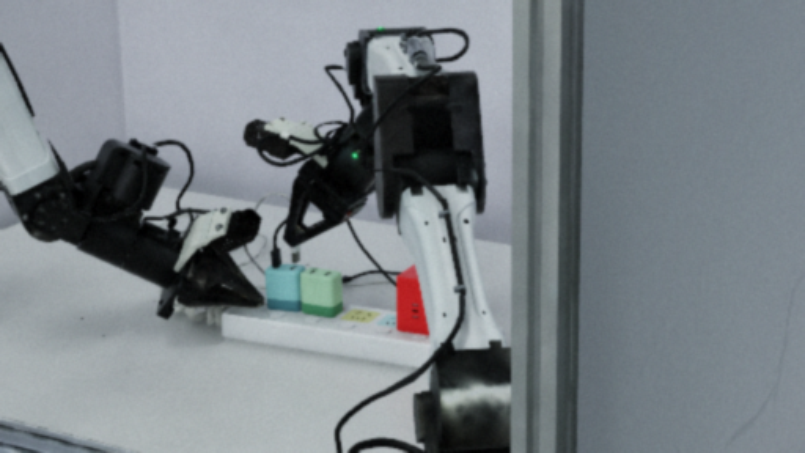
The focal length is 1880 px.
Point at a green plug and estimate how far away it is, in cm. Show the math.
Location: (329, 296)
Edge pixels: (321, 269), (321, 316)
Span in the image = 316 - 269 = 47 px
True span ≈ 5.0 cm
Distance = focal length × true span / span in the image = 1880 × 5.0 / 47 = 200.0 cm
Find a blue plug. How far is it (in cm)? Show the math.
Location: (279, 287)
Edge pixels: (285, 264), (285, 311)
Span in the image = 311 - 264 = 47 px
True span ≈ 5.0 cm
Distance = focal length × true span / span in the image = 1880 × 5.0 / 47 = 200.0 cm
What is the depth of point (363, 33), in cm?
184.3
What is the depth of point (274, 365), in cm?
193.9
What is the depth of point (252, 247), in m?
2.309
